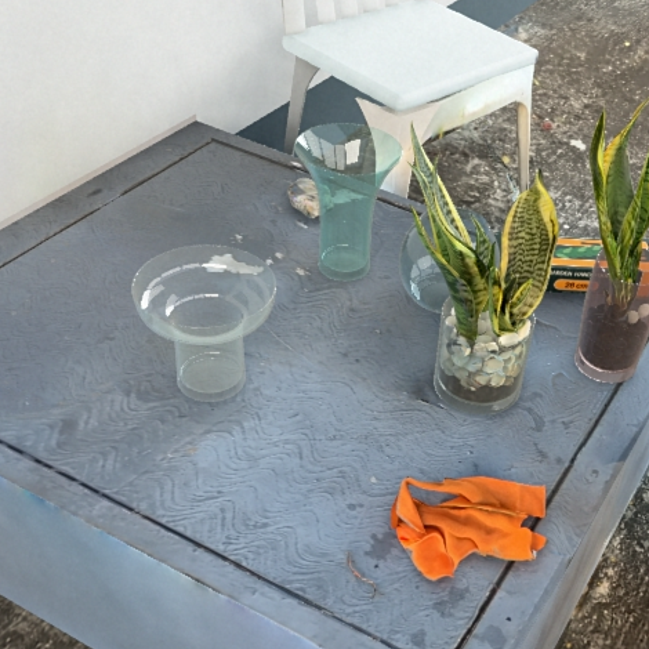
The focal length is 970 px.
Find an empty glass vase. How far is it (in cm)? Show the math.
Position in the image: (210, 319)
Endpoints: (180, 247), (244, 362)
Size in the image = √((244 - 180)² + (362 - 247)²) = 132 px
Physical size ≈ 18.3 cm
Distance = focal length × physical size / size in the image = 970 × 18.3 / 132 = 134.5 cm
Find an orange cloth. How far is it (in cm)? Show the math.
Position in the image: (495, 510)
Endpoints: (396, 528), (528, 528)
Size in the image = 528 - 396 = 132 px
Physical size ≈ 16.7 cm
Distance = focal length × physical size / size in the image = 970 × 16.7 / 132 = 122.7 cm
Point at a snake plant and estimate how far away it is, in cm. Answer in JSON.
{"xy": [623, 227], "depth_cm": 136.9}
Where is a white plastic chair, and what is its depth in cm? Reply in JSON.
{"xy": [497, 69], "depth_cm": 205.4}
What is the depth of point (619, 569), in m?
1.618
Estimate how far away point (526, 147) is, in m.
2.287
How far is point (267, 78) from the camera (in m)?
2.176
